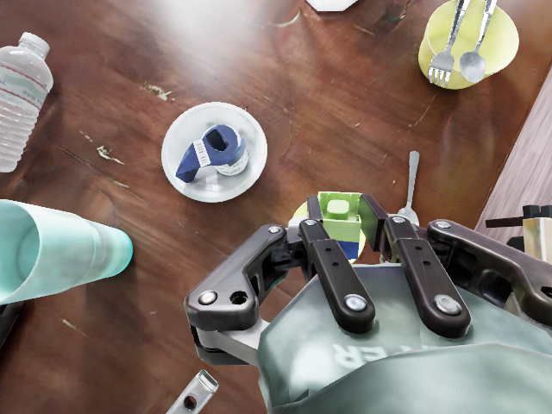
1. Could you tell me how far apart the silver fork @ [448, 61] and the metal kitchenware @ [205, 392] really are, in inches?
18.0 in
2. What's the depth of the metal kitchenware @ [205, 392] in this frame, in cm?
21.2 cm
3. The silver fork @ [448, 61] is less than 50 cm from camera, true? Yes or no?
yes
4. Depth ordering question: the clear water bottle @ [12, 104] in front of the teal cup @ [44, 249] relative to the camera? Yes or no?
no
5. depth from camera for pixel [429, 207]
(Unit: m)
0.335 m
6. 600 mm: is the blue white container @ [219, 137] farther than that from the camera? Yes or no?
no
